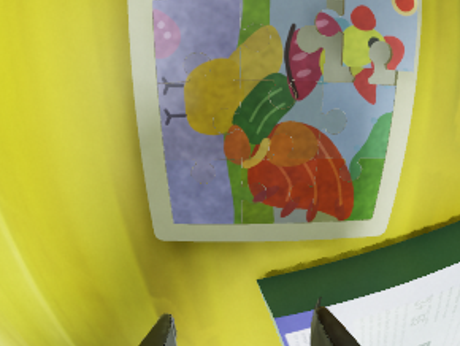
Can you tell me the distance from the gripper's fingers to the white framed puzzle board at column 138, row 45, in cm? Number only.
10.2
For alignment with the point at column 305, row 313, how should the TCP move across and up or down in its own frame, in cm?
2.8 to the right, 2.4 down
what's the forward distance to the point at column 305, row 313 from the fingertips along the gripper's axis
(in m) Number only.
0.022
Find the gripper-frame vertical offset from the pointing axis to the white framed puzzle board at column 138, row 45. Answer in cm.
8.4 up
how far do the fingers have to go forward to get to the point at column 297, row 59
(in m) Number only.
0.044
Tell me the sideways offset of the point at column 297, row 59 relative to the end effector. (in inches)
0.7 to the right
